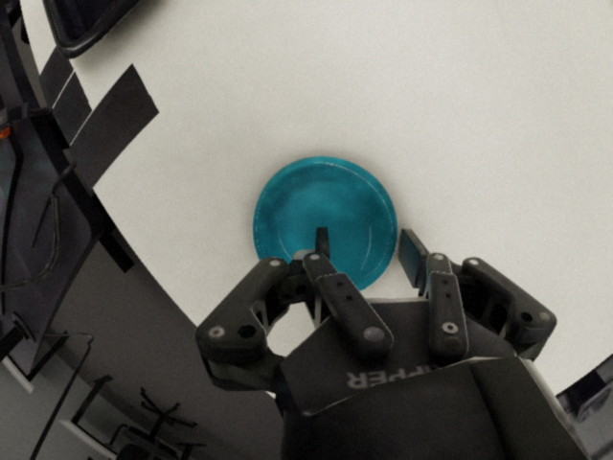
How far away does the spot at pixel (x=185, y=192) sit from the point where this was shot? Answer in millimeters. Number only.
183
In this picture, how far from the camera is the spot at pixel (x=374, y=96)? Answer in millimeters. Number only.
145
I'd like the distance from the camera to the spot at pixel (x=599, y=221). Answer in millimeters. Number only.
149
